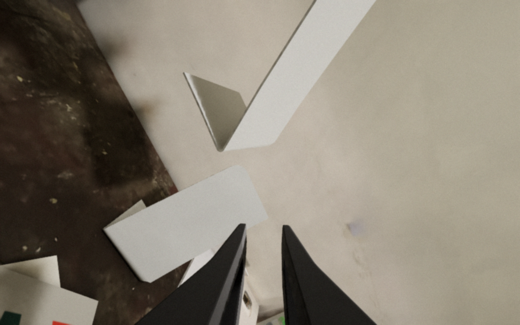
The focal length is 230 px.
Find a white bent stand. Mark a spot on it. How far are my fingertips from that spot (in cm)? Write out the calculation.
Where the fingertips would meet: at (264, 234), depth ~ 11.0 cm
White bent stand: at (157, 229), depth ~ 32.7 cm
Ahead = object depth - fingertip depth = 32.7 - 11.0 = 21.7 cm
Right of the fingertips ~ -14.5 cm
Down from the fingertips ~ 5.9 cm
Straight-line distance = sqrt(ahead**2 + right**2 + down**2) = sqrt(21.7**2 + (-14.5)**2 + 5.9**2) = 26.8 cm
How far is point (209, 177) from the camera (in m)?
0.34
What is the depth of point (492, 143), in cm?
41.4
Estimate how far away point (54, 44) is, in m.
0.34
